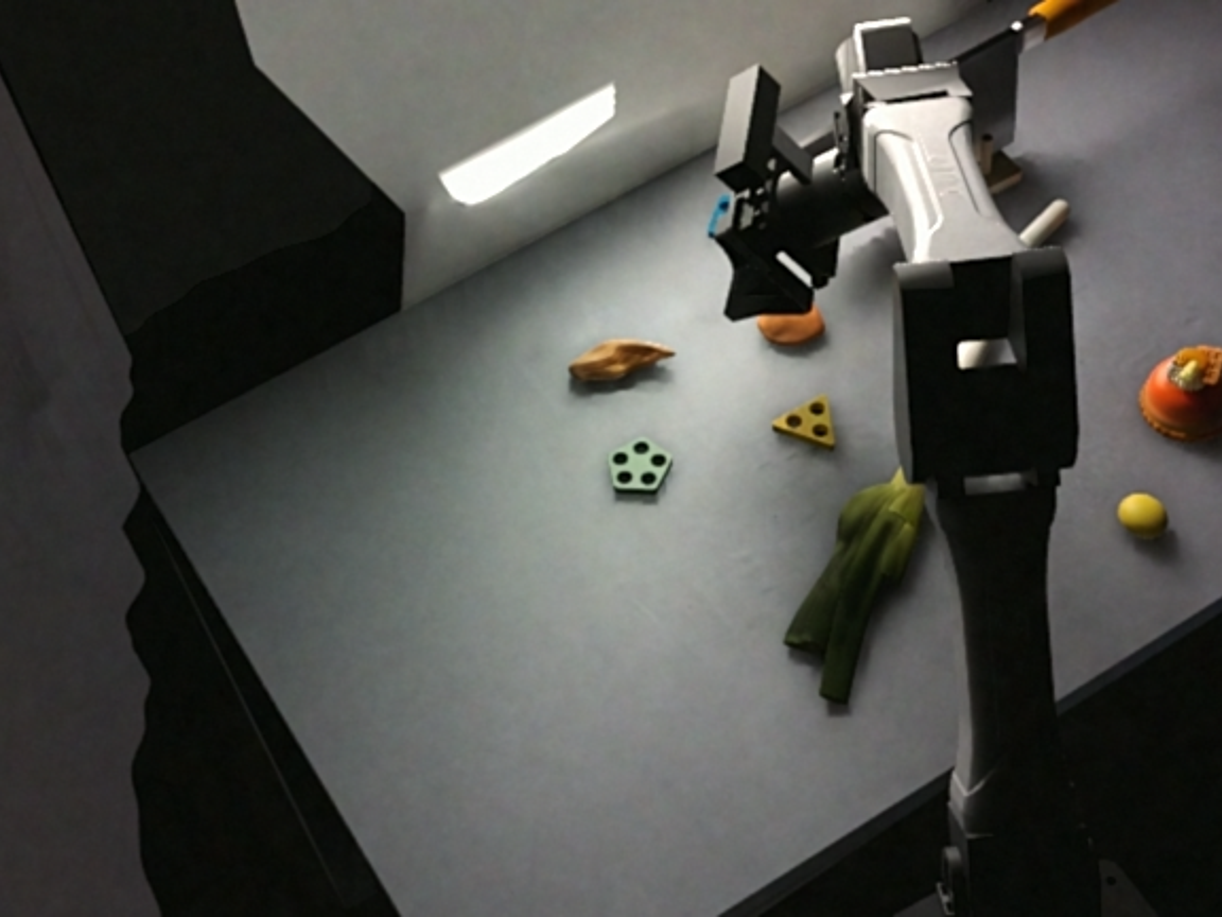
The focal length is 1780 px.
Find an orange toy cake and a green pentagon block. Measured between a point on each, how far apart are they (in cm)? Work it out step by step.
Orange toy cake: pixel (1186, 395), depth ~ 130.2 cm
Green pentagon block: pixel (633, 470), depth ~ 137.0 cm
Difference across the image ~ 40.2 cm
Depth difference = 137.0 - 130.2 = 6.8 cm
Straight-line distance = sqrt(difference across the image**2 + depth difference**2) = sqrt(40.2**2 + 6.8**2) = 40.8 cm
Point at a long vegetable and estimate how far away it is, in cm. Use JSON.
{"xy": [834, 612], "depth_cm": 126.0}
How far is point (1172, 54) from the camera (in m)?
1.574
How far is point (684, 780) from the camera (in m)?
1.216
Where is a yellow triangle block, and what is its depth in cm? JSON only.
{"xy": [811, 425], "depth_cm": 137.2}
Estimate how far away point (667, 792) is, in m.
1.212
